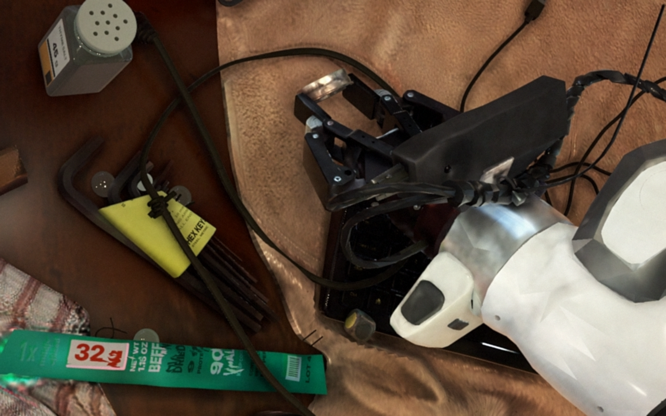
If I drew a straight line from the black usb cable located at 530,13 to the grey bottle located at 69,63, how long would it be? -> 46.5 centimetres
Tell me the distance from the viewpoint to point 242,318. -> 74.7 centimetres
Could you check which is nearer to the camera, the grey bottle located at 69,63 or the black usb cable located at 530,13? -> The grey bottle
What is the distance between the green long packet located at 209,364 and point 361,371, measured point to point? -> 12.4 centimetres
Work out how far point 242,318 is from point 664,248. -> 32.0 centimetres
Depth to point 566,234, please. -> 62.3 centimetres
